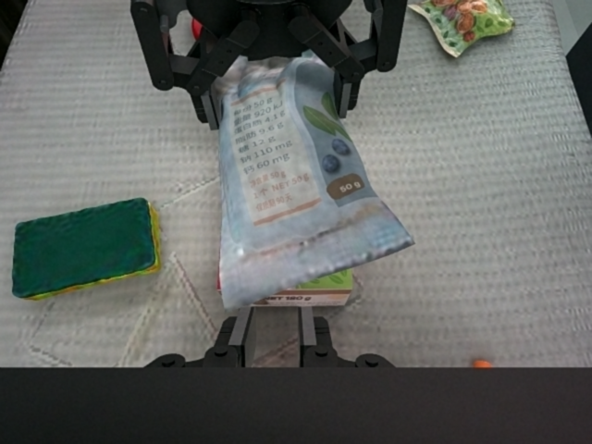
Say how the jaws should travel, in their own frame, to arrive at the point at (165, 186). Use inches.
It needs 4 in left, 1 in up and 8 in forward.
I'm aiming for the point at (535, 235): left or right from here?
Right, judging by the image.
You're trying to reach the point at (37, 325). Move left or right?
Left!
